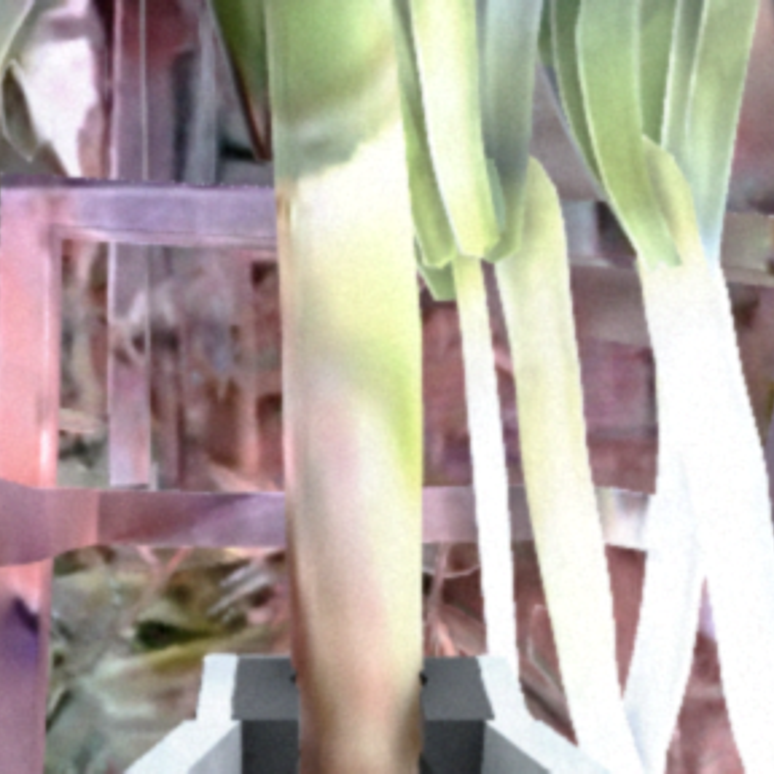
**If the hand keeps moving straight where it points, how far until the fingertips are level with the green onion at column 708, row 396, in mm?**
~181 millimeters

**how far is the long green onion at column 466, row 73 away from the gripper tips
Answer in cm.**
~24.5 centimeters

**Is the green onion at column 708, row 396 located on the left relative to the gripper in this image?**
no

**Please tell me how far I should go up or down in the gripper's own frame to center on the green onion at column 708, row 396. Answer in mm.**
down 16 millimeters

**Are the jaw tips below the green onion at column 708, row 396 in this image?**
yes

